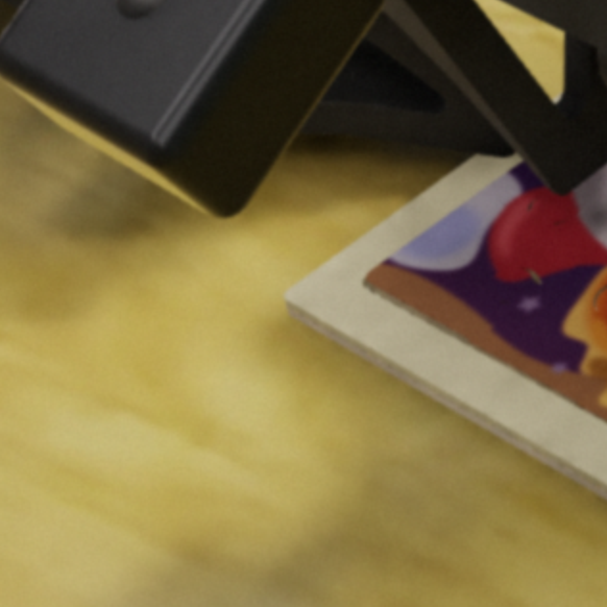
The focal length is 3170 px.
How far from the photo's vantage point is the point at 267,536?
1.758ft

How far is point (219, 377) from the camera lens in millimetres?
571

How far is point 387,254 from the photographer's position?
22.87 inches

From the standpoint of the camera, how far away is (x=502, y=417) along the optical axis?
53.9cm

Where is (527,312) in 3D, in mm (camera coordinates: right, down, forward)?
(39, 2, 559)

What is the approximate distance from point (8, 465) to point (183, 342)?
0.041m

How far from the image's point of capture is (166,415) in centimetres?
56.6

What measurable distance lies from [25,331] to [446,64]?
0.339 ft

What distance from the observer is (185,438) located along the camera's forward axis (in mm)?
560

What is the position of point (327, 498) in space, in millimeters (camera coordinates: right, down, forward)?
(4, 33, 540)

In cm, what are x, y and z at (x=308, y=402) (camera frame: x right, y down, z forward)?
(0.1, 1.7, 56.1)

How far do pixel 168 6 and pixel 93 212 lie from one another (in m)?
0.177

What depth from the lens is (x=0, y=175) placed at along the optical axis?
0.636 meters

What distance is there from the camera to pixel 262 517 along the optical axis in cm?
54.0

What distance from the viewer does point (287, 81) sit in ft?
1.461
